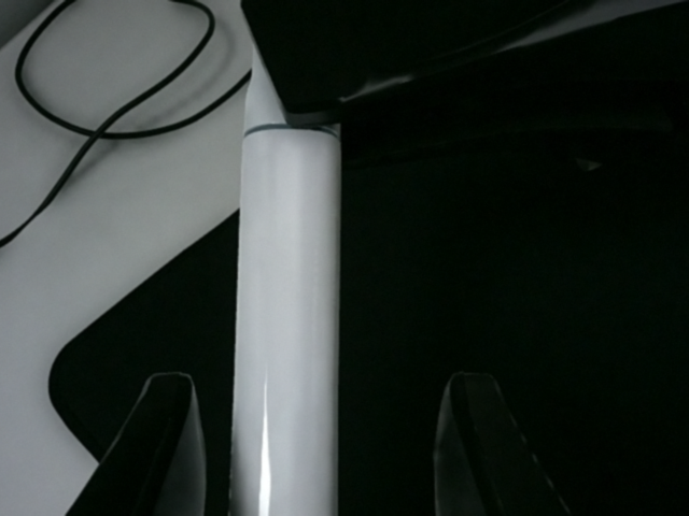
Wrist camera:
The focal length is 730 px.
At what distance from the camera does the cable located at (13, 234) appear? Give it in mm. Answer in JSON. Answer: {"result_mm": 280}
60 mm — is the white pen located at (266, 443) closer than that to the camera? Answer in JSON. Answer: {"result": false}
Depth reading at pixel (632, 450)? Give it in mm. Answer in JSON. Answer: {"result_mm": 246}
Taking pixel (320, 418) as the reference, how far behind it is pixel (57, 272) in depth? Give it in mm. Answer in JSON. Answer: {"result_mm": 172}
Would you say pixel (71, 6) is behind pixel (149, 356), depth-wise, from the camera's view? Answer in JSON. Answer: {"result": true}
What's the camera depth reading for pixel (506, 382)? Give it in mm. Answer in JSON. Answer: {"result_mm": 256}
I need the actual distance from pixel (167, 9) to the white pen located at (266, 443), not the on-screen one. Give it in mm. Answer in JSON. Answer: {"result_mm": 285}
